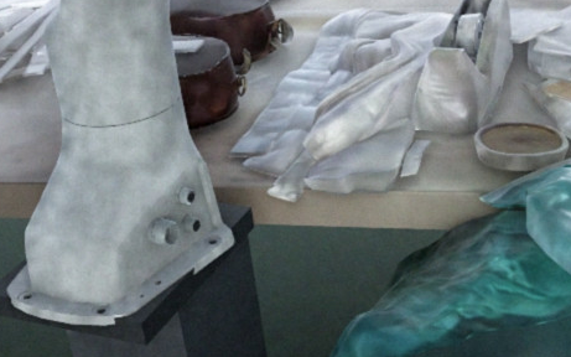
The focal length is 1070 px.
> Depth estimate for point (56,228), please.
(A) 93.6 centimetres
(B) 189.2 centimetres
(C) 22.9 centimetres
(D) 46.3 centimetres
A
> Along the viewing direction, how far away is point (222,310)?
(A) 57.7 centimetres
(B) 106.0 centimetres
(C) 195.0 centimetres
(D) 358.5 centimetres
B
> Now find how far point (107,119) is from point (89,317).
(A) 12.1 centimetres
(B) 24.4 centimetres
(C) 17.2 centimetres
C
